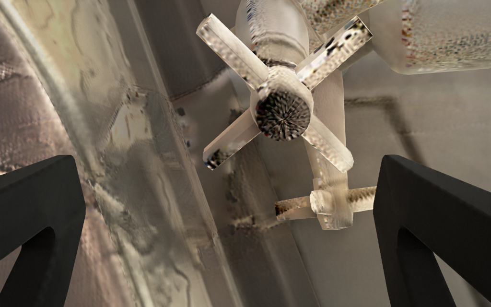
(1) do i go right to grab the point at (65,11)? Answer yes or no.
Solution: no
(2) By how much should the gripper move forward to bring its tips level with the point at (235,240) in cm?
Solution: 11.4
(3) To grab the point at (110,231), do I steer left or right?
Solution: left
